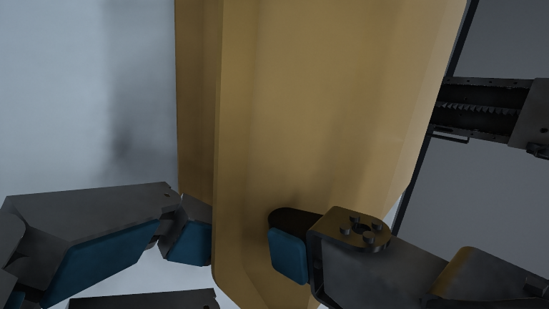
- lens-to-point (203, 113) distance (inches): 6.5
- depth order point (242, 275) vs point (125, 247) - farther: point (242, 275)
- point (480, 114) to point (204, 61) straight line (inches): 27.0
- farther one between point (194, 212) and point (204, 61): point (204, 61)
- more remote of point (480, 114) and point (343, 167): point (480, 114)
- point (343, 167) / point (242, 275) distance (inches): 3.1
